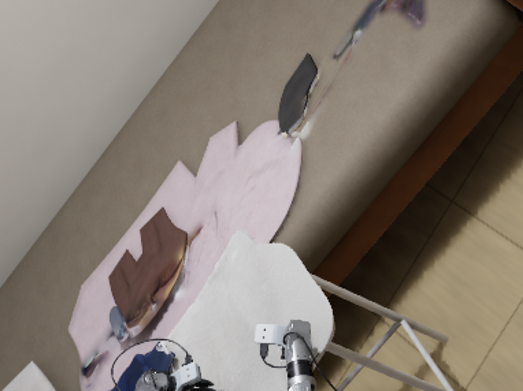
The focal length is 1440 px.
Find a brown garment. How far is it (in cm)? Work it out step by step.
Pixel: (159, 275)
Edges: (121, 312), (177, 228)
Size in the image = sqrt((177 - 121)^2 + (312 - 228)^2) = 101 px
Actual size: about 32.5 cm
Depth = focal length * actual size / size in the image = 1440 * 32.5 / 101 = 463.4 cm
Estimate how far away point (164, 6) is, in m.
4.88
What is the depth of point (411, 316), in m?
4.41
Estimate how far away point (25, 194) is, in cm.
513.2
